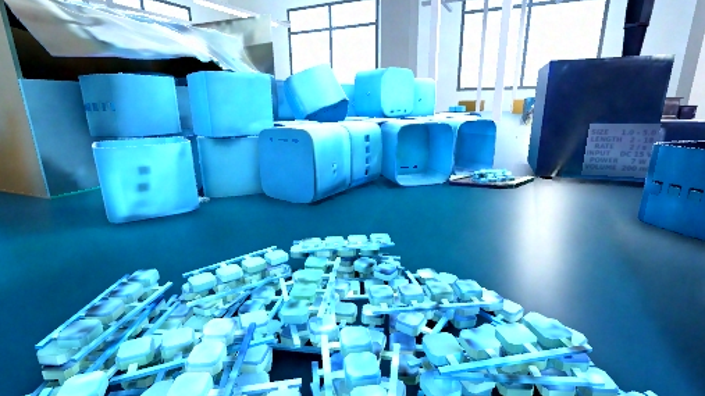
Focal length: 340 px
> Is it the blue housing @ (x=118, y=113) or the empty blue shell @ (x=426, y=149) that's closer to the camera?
For the blue housing @ (x=118, y=113) versus the empty blue shell @ (x=426, y=149), closer to the camera is the blue housing.
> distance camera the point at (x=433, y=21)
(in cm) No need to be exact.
From where the picture was taken, the point at (x=433, y=21) is about 175cm away.
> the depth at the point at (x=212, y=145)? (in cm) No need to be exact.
The point at (x=212, y=145) has a depth from the camera of 36cm.
